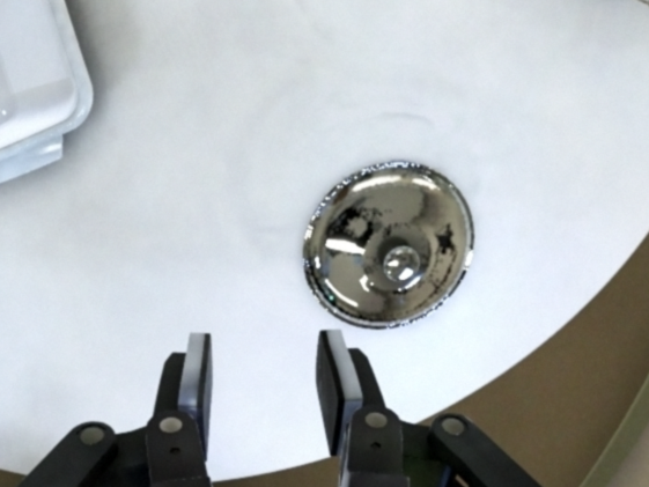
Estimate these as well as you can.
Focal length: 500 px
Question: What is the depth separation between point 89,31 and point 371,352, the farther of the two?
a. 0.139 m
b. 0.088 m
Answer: b

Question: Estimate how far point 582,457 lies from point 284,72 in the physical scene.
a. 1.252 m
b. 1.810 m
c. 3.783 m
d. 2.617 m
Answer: b

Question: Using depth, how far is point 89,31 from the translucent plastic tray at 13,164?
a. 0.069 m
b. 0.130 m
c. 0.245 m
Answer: a

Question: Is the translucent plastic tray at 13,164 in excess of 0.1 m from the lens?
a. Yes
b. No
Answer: a

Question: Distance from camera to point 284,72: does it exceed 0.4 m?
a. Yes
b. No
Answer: b

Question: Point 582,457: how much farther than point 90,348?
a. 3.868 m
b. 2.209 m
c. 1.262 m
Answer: c

